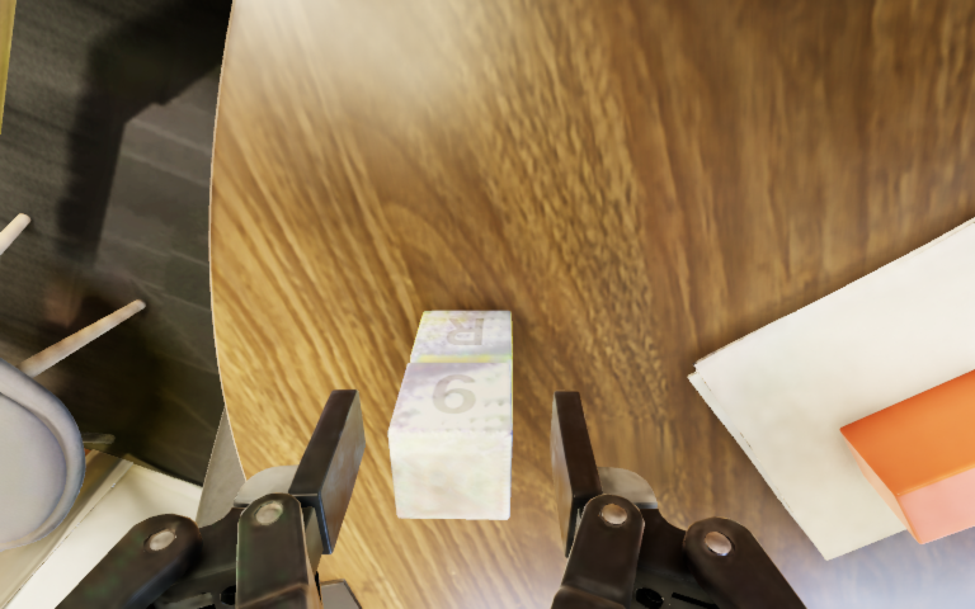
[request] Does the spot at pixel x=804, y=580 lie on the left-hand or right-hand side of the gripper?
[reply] To reach the spot at pixel x=804, y=580, the hand has to go right.
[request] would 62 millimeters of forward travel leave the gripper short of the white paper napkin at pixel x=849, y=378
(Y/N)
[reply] N
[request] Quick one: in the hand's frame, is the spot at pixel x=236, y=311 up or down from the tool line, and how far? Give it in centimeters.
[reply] The up/down offset of the spot at pixel x=236, y=311 from the tool axis, in the gripper frame, is 1.2 centimeters up.
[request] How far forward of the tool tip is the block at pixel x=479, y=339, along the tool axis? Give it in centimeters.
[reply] The forward distance from the fingertips along the approach axis to the block at pixel x=479, y=339 is 1.5 centimeters.
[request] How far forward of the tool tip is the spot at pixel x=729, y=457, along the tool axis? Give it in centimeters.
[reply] The gripper's remaining advance to be level with the spot at pixel x=729, y=457 is 3.1 centimeters.
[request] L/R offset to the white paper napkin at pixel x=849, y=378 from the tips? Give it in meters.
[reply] To be in line with the white paper napkin at pixel x=849, y=378, the fingertips should slide 0.133 meters right.
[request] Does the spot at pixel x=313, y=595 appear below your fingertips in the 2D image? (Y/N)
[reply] Y.
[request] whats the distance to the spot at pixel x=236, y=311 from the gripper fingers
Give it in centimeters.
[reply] Measured from the fingertips, the spot at pixel x=236, y=311 is 8.5 centimeters away.
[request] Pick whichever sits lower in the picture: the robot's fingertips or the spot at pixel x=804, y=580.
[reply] The spot at pixel x=804, y=580 is lower in the picture.
